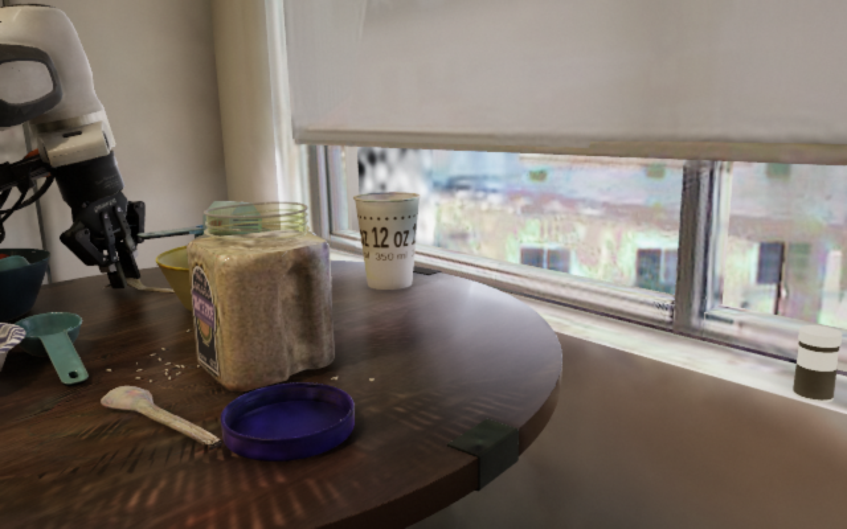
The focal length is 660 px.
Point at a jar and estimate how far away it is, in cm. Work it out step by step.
Pixel: (257, 274)
Edges: (192, 302), (330, 289)
Apparent size = √((330 − 192)² + (302 − 289)²) = 139 px
Actual size ≈ 12.4 cm
Depth = focal length × actual size / apparent size = 660 × 12.4 / 139 = 58.9 cm
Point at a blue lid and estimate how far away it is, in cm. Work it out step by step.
Pixel: (289, 431)
Edges: (222, 430), (354, 413)
Apparent size = √((354 − 222)² + (430 − 413)²) = 133 px
Actual size ≈ 9.3 cm
Depth = focal length × actual size / apparent size = 660 × 9.3 / 133 = 46.2 cm
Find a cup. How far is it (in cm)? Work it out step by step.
Pixel: (385, 246)
Edges: (361, 240), (415, 240)
Apparent size = 415 − 361 = 54 px
Actual size ≈ 7.1 cm
Depth = focal length × actual size / apparent size = 660 × 7.1 / 54 = 86.8 cm
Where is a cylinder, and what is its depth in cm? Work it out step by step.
Pixel: (811, 366)
Edges: (812, 401), (821, 326)
Apparent size = √((821 − 812)² + (401 − 326)²) = 76 px
Actual size ≈ 11.0 cm
Depth = focal length × actual size / apparent size = 660 × 11.0 / 76 = 95.5 cm
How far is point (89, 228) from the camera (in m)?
0.850
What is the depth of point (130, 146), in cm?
208.4
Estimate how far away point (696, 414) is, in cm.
111.0
